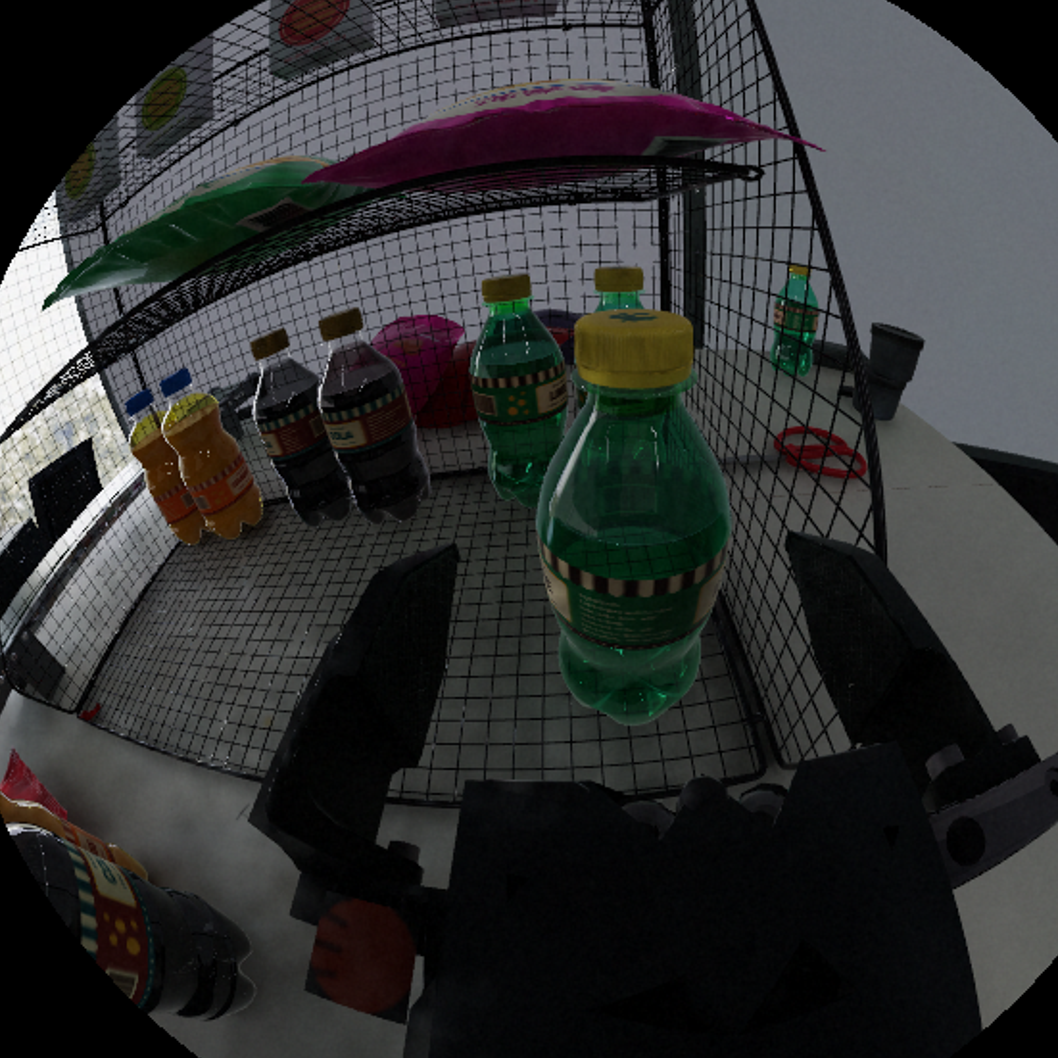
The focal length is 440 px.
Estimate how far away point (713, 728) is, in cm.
17.8
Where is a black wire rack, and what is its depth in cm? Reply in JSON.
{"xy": [521, 164], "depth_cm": 8.9}
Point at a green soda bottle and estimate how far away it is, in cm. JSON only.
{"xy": [609, 588], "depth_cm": 11.4}
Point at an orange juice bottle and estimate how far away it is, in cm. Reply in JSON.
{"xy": [227, 488], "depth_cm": 28.6}
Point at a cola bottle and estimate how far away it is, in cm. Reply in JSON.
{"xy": [381, 421], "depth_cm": 25.0}
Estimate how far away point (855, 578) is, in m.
0.070
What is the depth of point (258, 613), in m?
0.249
